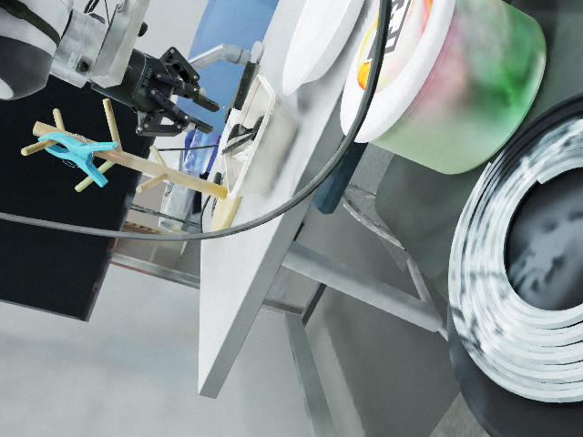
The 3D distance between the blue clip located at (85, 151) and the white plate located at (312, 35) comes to 1.3 ft.
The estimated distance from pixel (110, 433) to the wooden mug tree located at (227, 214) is 2.5 ft.
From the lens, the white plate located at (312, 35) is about 2.5 ft away.
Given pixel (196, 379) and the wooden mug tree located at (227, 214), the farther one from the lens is pixel (196, 379).
